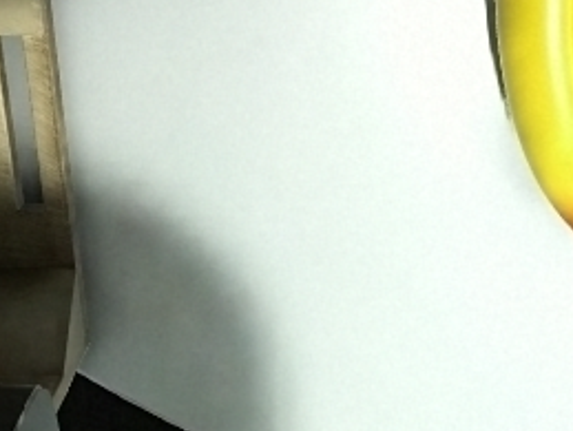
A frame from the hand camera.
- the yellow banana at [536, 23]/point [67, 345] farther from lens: Point [67, 345].
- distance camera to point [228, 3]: 40.3 centimeters.
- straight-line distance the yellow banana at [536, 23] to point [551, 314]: 13.7 centimeters.
